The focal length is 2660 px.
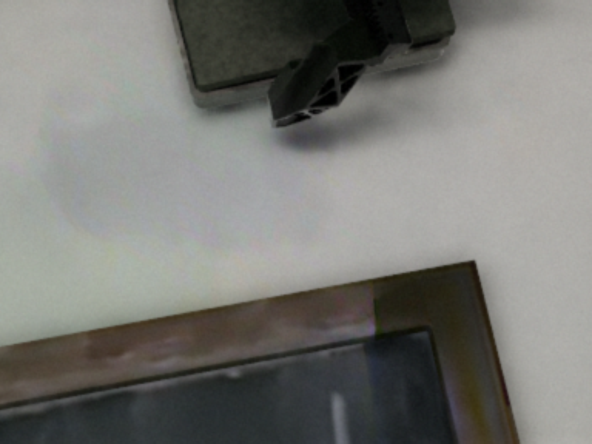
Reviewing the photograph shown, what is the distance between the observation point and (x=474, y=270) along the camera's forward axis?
41.91 inches

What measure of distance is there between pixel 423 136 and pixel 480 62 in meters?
0.042

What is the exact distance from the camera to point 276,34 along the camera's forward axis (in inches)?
42.39

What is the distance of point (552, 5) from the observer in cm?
111.8

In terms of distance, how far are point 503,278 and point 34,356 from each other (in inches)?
7.49

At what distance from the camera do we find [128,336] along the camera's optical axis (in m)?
1.050

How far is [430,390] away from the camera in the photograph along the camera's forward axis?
1.048 m

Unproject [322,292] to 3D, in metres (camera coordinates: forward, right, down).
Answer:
(1.059, 0.011, 0.028)

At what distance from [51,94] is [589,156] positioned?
0.223 metres

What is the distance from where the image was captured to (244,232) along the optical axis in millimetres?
1076

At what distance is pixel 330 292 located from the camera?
1.059 meters

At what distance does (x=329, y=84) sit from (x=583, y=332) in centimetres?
14.6

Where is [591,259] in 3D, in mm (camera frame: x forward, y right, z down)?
(1075, 119, 15)

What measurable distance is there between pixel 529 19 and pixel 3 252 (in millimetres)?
240

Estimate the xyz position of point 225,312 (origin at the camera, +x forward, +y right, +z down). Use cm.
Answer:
(105.5, -2.8, 3.6)

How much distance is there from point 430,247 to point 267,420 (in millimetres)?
100

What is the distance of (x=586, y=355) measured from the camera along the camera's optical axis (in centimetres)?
106.0

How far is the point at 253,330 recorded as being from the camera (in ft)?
3.453
